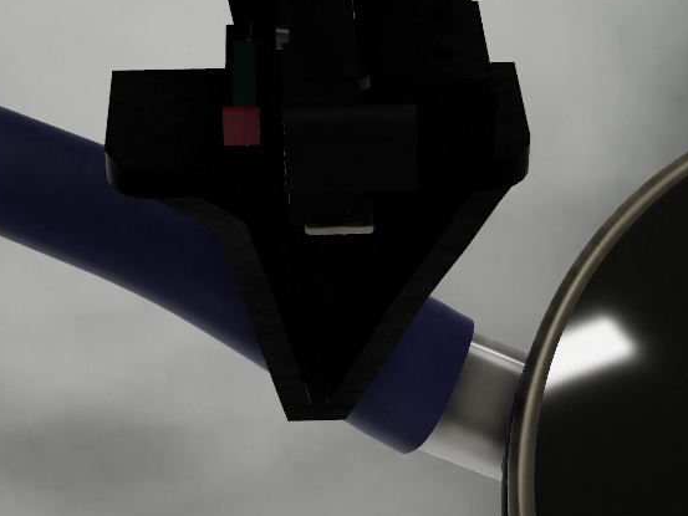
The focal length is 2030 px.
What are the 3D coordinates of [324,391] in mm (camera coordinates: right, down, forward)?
(-3, 23, 351)

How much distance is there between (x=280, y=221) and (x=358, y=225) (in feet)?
0.195

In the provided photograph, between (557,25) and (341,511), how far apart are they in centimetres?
13.0

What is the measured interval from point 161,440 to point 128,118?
16.2 centimetres

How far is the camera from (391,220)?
0.326 metres

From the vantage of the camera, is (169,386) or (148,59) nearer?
(169,386)

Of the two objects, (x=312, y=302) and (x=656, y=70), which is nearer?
(x=312, y=302)

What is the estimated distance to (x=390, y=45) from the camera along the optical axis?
0.938ft

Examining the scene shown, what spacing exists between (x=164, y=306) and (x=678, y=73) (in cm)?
16.8

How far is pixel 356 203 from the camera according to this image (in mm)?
266

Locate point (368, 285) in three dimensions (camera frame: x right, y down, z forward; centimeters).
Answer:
(0.4, 0.5, 33.6)

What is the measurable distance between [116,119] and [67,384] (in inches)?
6.47

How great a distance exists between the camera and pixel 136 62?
0.480 metres

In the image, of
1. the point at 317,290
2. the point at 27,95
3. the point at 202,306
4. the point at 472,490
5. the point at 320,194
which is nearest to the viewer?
the point at 320,194

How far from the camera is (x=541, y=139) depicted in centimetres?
47.6

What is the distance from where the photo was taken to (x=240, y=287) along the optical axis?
32.3cm

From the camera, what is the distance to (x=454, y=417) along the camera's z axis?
1.245ft

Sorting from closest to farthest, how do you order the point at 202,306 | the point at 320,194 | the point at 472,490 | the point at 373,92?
the point at 320,194, the point at 373,92, the point at 202,306, the point at 472,490

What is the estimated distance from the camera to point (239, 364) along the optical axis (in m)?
0.453

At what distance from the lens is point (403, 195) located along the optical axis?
322mm

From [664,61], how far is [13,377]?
0.170 metres

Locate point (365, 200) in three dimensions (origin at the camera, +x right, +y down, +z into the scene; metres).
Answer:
(0.003, -0.008, 0.272)

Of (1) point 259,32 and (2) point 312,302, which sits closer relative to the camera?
(1) point 259,32
